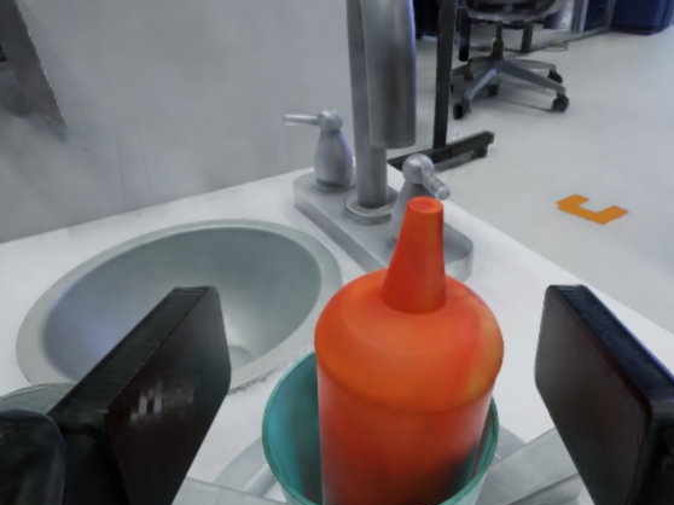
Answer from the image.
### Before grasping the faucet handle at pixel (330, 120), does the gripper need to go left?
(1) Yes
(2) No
1

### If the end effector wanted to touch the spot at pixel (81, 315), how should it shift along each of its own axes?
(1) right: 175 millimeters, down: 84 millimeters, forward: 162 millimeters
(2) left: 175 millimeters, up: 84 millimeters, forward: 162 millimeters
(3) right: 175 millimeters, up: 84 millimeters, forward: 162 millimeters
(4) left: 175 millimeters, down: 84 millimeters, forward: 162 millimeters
4

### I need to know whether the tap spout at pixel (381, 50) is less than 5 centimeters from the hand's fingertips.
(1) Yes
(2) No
2

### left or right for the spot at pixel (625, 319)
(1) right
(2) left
1

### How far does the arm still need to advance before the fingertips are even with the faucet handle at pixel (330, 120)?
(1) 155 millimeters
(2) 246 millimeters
2

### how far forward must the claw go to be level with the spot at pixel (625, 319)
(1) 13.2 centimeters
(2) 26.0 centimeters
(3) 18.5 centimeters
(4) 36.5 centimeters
1

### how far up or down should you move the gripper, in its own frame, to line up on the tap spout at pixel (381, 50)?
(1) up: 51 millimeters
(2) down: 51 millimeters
1

